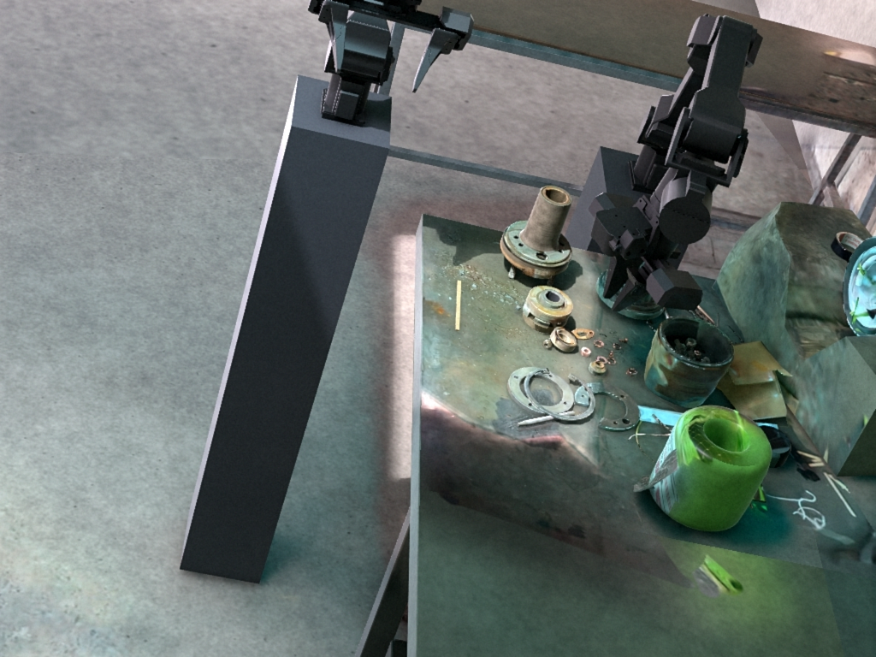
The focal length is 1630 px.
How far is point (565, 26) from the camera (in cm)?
362.8
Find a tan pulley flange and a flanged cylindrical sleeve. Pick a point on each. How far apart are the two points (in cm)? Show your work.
Tan pulley flange: pixel (557, 310), depth ≈ 201.3 cm
Flanged cylindrical sleeve: pixel (536, 257), depth ≈ 206.4 cm
Offset in the image plane ≈ 7.1 cm
Depth offset = 206.4 − 201.3 = 5.1 cm
Straight-line distance = √(offset in the image plane² + depth offset²) = √(7.1² + 5.1²) = 8.7 cm
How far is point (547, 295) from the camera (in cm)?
203.6
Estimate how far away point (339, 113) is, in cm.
226.3
